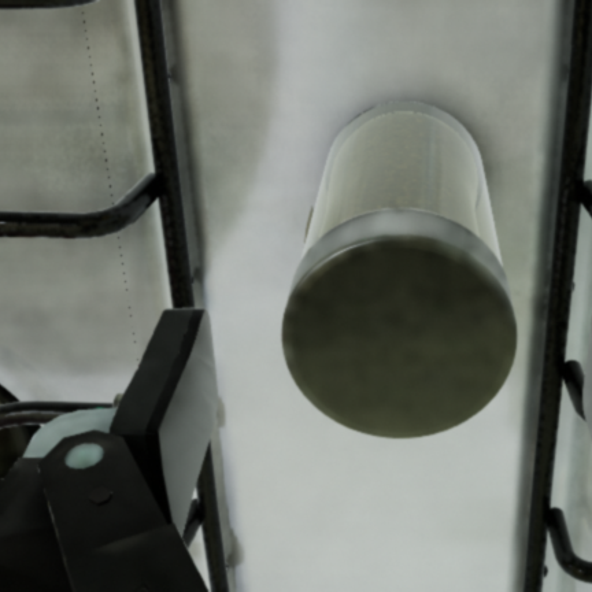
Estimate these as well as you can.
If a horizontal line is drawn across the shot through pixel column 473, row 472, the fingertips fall above it.
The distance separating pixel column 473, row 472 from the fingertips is 0.14m.
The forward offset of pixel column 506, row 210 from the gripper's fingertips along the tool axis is 0.09m.
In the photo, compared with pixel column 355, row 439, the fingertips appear higher.
